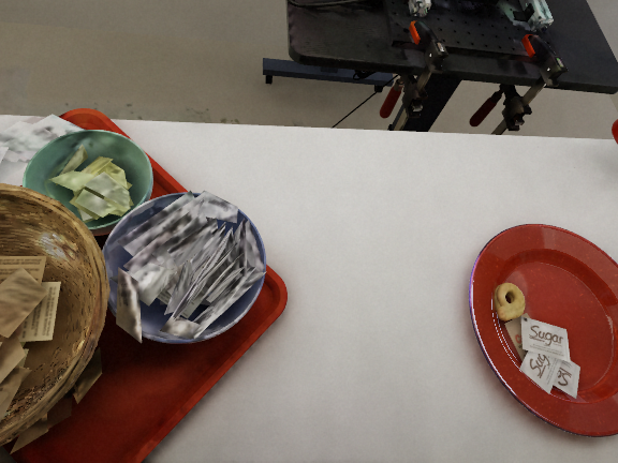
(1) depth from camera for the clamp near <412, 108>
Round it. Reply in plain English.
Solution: Relative to the camera, the clamp near <412, 108> sits at a depth of 0.67 meters.
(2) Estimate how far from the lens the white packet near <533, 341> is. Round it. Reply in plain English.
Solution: From the lens, the white packet near <533, 341> is about 0.47 meters away.
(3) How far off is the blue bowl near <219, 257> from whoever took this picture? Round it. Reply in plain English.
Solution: The blue bowl near <219, 257> is at a depth of 0.41 meters.
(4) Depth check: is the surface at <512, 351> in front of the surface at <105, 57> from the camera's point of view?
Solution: Yes
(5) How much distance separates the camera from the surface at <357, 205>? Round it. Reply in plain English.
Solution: The range from the camera to the surface at <357, 205> is 0.52 meters.
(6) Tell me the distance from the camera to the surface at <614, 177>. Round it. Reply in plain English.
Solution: The range from the camera to the surface at <614, 177> is 0.63 meters.
